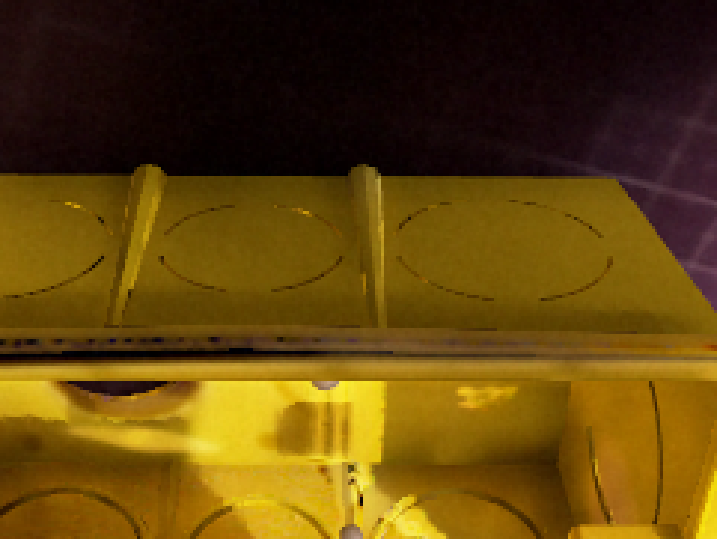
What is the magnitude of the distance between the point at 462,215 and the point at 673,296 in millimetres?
28

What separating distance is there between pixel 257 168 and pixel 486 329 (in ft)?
0.162

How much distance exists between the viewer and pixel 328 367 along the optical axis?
12.4cm

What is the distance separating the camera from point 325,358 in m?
0.123

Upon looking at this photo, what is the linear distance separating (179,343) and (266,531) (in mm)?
68

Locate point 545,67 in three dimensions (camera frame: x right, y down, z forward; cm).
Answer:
(2.2, -2.4, 15.8)

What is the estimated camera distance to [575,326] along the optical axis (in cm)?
13.3

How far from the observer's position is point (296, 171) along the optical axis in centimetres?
16.5

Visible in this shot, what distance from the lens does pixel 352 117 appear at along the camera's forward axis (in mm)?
161

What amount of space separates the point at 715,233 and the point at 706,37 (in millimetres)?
29

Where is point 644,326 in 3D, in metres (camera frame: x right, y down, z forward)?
(0.029, 0.006, 0.133)

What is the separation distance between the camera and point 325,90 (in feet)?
0.520

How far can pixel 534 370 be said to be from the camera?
125mm

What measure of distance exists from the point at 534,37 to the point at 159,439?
0.260 feet

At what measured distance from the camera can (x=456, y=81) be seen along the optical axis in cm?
15.9

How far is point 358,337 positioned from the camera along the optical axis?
4.87 inches

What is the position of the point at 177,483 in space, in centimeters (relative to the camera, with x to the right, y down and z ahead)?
(-2.7, 3.2, 18.8)

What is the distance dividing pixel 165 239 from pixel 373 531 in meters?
0.059
